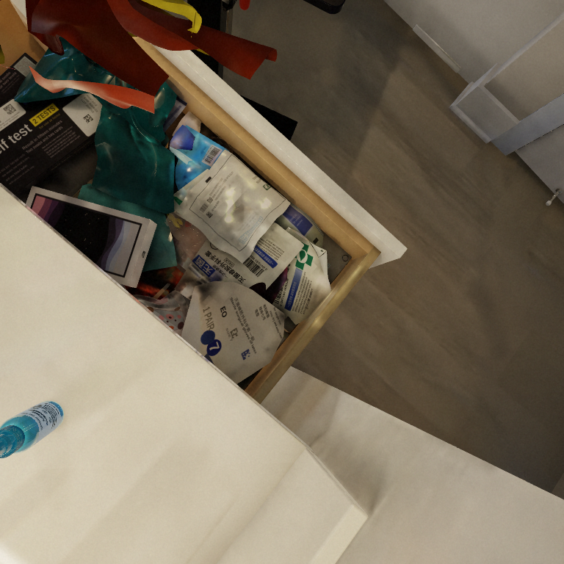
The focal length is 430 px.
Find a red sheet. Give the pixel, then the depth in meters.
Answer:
(100,32), 0.296 meters

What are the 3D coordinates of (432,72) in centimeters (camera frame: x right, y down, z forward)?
(57.2, -79.5, 162.6)

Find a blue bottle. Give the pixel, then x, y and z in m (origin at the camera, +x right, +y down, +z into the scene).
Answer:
[34, 427], at (-0.212, 0.124, 0.366)

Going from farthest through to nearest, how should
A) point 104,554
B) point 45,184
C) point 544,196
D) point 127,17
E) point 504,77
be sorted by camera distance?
point 544,196 → point 504,77 → point 45,184 → point 104,554 → point 127,17

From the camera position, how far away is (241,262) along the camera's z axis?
0.625 meters

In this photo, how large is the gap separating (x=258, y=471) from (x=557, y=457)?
1.580m

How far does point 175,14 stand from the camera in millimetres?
1462

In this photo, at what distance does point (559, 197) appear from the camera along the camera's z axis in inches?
64.04

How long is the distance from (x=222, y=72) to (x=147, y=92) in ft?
3.612

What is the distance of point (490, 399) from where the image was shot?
155.0 cm

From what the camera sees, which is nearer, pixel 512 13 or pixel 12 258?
pixel 12 258

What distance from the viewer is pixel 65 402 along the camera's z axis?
0.444 metres

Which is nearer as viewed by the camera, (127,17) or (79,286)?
(127,17)

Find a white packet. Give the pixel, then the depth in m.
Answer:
[215,208], 0.635 m

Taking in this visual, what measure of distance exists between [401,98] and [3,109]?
1371 millimetres

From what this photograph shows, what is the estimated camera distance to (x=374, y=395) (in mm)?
1472

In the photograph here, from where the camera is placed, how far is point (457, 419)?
4.987ft

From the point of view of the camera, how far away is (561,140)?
1.442 meters

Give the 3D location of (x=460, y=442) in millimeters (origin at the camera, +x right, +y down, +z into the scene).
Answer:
(632, 567, 1514)
